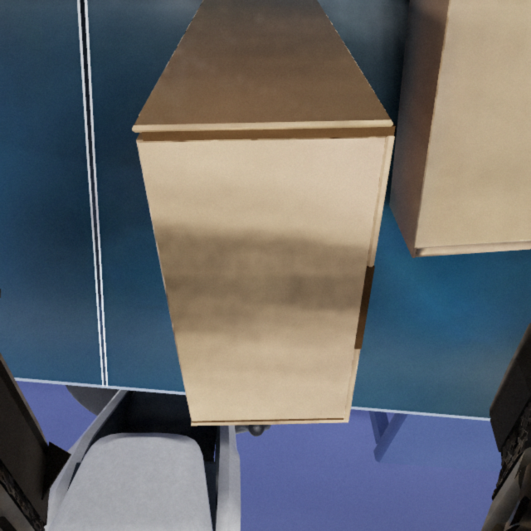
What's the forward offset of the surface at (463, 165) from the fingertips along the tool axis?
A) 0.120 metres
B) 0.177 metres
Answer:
A) 0.120 metres
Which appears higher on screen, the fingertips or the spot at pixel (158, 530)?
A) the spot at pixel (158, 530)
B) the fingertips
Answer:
B) the fingertips
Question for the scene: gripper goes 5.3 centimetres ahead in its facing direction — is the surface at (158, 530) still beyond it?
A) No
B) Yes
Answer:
B) Yes
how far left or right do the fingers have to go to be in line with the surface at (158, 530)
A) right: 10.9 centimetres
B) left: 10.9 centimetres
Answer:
B) left: 10.9 centimetres
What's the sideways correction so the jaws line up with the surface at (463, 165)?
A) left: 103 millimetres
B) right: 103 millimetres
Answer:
B) right: 103 millimetres
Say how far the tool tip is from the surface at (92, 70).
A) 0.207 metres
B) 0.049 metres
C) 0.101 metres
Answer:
A) 0.207 metres
